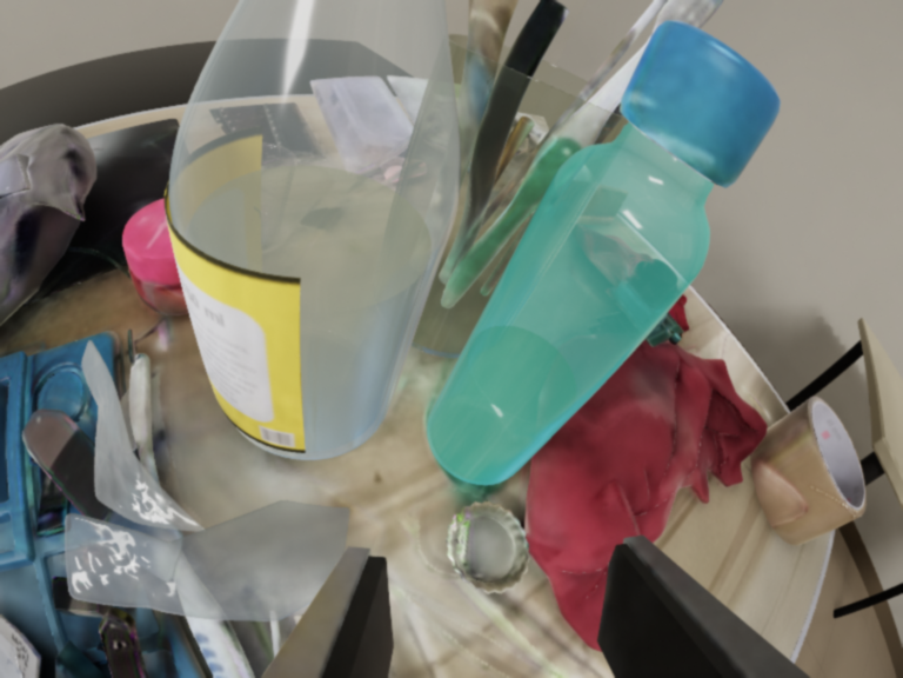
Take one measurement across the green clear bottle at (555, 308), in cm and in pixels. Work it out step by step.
True size: about 3.6 cm
Opposite edges: (503, 271), (626, 360)
Size in the image = sqrt((626 - 503)^2 + (360 - 271)^2) = 152 px
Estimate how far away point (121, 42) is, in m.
0.821
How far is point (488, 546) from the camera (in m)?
0.124
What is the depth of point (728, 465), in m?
0.176
